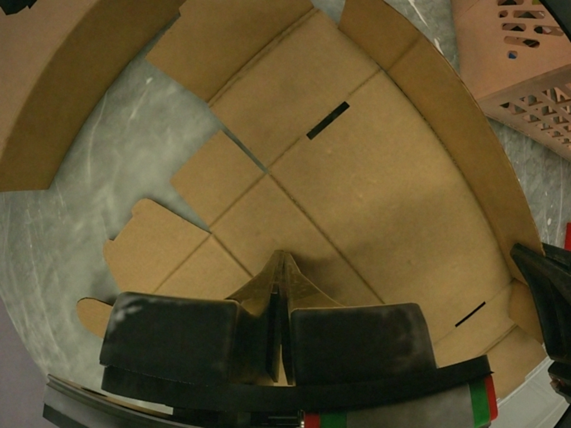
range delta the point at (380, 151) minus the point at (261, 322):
7.6 cm
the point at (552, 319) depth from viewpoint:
8.5 cm
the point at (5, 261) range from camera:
15.3 cm
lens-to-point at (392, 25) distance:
8.5 cm
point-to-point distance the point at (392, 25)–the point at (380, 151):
7.0 cm
